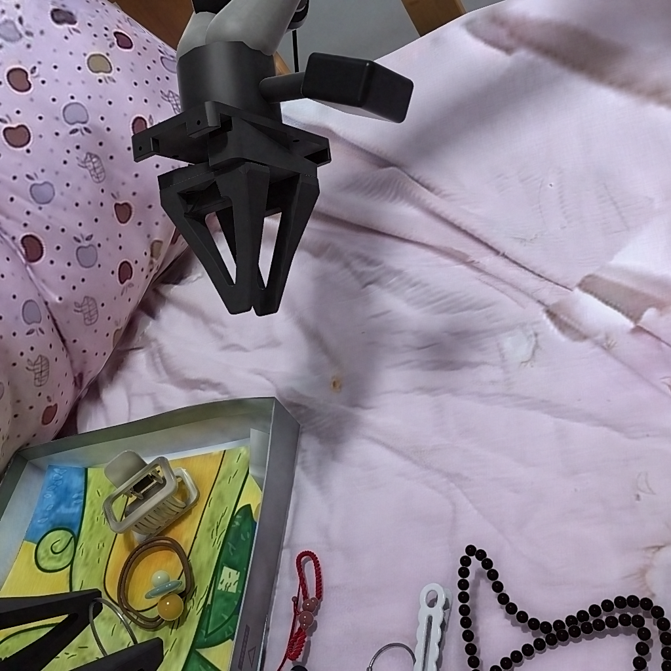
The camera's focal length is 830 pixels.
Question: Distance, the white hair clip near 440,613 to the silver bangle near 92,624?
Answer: Just about 18.1 centimeters.

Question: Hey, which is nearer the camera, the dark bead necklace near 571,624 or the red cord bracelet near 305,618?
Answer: The dark bead necklace is closer.

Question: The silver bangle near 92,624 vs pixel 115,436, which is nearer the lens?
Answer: The silver bangle near 92,624, by the look of it.

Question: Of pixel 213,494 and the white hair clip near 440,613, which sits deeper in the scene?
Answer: That would be pixel 213,494.

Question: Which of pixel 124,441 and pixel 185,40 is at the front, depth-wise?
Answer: Pixel 185,40 sits closer.

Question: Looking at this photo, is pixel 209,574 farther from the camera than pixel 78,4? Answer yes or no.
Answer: no

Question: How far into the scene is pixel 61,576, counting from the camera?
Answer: It's roughly 61.5 centimeters from the lens.

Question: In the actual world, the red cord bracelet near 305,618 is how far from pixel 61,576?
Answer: Approximately 22.5 centimeters.

